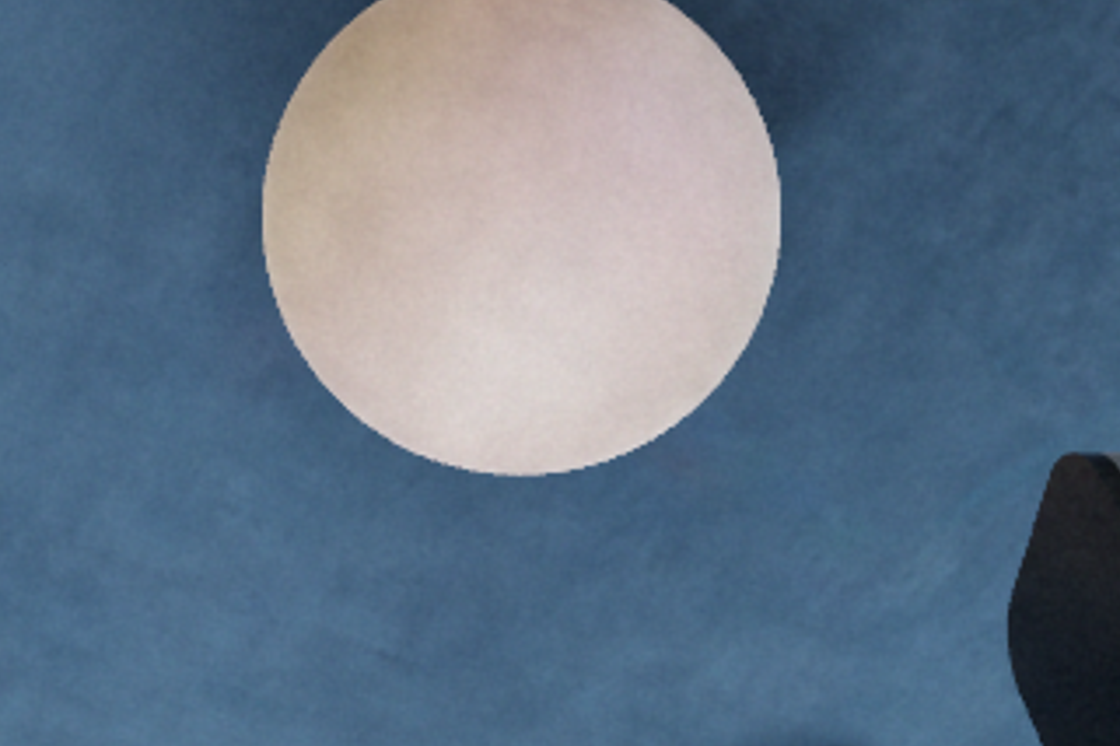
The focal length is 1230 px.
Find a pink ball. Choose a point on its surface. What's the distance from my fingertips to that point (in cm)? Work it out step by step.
Where the fingertips would meet: pixel (442, 486), depth ≈ 9.4 cm
Pink ball: pixel (526, 292), depth ≈ 12.3 cm
Ahead = object depth - fingertip depth = 12.3 - 9.4 = 2.9 cm
Right of the fingertips ≈ 0.7 cm
Down from the fingertips ≈ -1.3 cm
Straight-line distance = √(ahead² + right² + down²) = √(2.9² + 0.7² + (-1.3)²) = 3.3 cm
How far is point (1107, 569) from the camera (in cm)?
7.8
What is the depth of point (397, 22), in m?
0.135
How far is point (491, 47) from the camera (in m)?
0.128
